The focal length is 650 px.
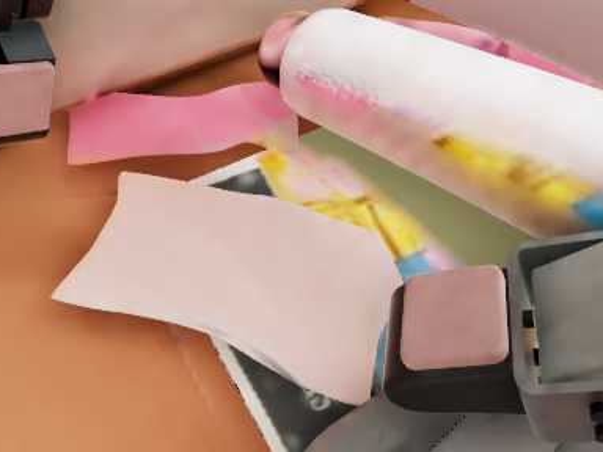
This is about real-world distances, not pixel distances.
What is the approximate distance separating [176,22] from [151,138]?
0.117 ft

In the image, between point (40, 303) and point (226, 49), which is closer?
point (40, 303)

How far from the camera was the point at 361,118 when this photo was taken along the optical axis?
16.7 cm

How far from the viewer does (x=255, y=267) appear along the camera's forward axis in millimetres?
173

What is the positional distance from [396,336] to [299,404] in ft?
0.13

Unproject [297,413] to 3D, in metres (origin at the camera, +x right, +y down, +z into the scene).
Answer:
(-0.001, 0.046, 0.158)

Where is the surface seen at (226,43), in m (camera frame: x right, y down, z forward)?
(-0.024, -0.059, 0.212)

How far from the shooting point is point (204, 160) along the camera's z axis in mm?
203

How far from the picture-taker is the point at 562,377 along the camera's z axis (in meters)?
0.12

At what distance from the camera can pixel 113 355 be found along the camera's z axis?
17.3 centimetres

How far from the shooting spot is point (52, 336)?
17.7cm

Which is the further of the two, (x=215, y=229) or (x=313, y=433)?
(x=215, y=229)

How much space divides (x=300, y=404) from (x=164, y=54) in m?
0.12

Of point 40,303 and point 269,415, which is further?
point 40,303

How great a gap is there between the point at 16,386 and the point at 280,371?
2.72 inches

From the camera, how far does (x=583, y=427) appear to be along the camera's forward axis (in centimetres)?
11.8

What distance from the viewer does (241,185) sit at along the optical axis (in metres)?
0.19
